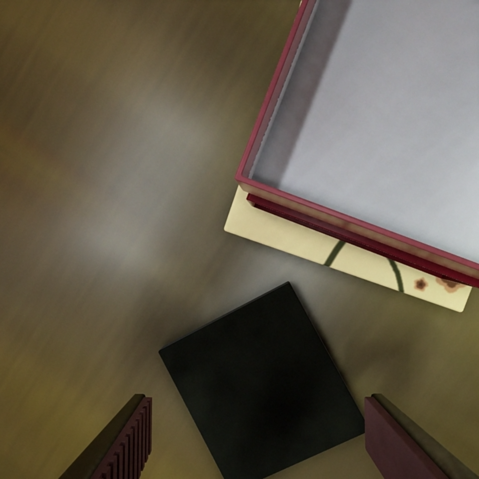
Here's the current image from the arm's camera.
Quick check: fingertips to the black insert card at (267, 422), along the approach axis, how far? -> 1.1 inches
remaining gripper advance to the surface at (22, 60)? -> 1.6 inches
How much approach distance remains between the fingertips and the surface at (241, 102)? -> 1.1 inches
Is the gripper more to the left than the surface at (22, 60) is? Return a boolean. -> false
Is the surface at (201, 162) positioned less than 3 inches from the arm's fingertips? Return a boolean. -> false
Shift needed to aim at the black insert card, excluding any forward motion? -> 0.3 inches right; 0.8 inches down
